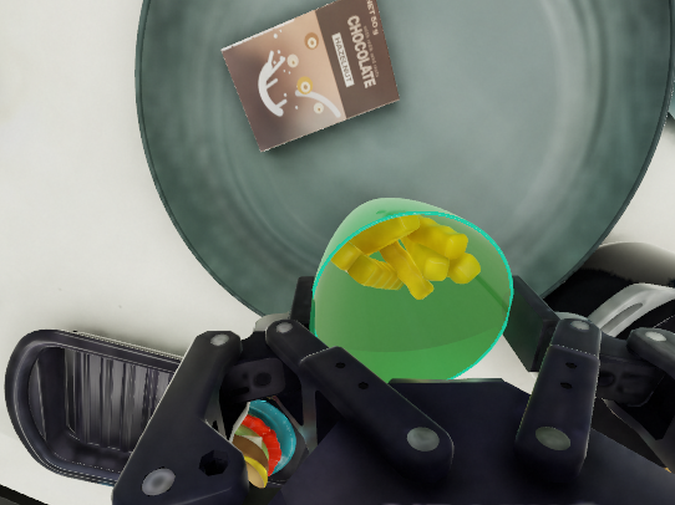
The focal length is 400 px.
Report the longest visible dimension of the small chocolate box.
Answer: 3 inches
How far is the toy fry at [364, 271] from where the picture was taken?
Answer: 7 inches
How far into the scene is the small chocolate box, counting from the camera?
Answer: 8 inches
